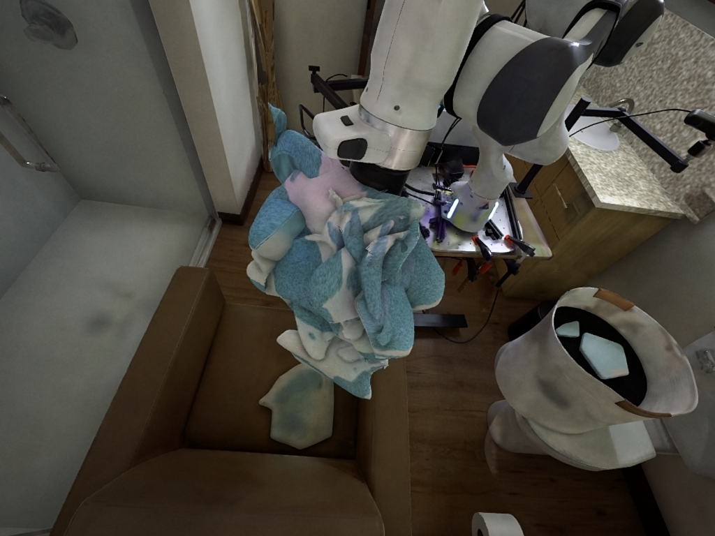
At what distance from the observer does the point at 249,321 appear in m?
1.184

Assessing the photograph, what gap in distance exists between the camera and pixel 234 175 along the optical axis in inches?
68.64

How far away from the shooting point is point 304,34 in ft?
5.727

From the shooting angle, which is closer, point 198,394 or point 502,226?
point 198,394

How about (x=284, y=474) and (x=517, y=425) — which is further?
(x=517, y=425)

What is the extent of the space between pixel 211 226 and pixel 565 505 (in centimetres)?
229.4

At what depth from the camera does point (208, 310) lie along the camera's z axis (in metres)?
1.055

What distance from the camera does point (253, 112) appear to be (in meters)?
1.964

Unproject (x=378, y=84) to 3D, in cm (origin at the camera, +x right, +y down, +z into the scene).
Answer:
(2.0, -18.0, 30.1)

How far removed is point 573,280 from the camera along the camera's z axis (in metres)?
1.826

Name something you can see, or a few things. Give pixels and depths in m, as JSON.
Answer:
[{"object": "white basket", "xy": [554, 383], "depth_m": 1.005}, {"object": "pale blue pentagon", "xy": [598, 357], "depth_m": 1.065}]

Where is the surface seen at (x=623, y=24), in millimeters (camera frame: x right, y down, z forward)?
(416, -381, 481)

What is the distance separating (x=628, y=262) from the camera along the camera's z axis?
5.223 ft

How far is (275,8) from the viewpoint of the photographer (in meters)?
1.652

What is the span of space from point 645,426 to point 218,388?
5.407ft

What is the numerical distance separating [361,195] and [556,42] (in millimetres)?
229

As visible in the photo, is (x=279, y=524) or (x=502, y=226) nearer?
(x=279, y=524)

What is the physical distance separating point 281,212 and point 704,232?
1.772 m
